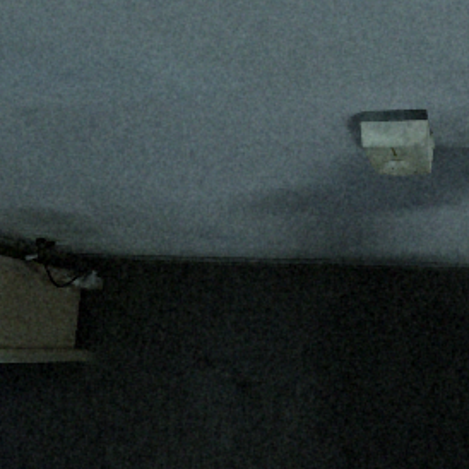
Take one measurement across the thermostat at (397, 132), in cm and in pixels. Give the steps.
Actual size ≈ 5.9 cm
Edge pixels: (397, 109), (397, 160)
Size in the image = 160 − 109 = 51 px
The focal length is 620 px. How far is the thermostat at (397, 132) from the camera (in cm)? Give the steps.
Depth = focal length × actual size ÷ size in the image = 620 × 5.9 ÷ 51 = 71.7 cm
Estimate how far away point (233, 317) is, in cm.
205.5
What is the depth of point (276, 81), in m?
0.635
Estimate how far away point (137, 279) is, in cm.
216.3
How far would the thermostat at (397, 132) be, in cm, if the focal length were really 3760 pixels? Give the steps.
Depth = focal length × actual size ÷ size in the image = 3760 × 5.9 ÷ 51 = 435.0 cm
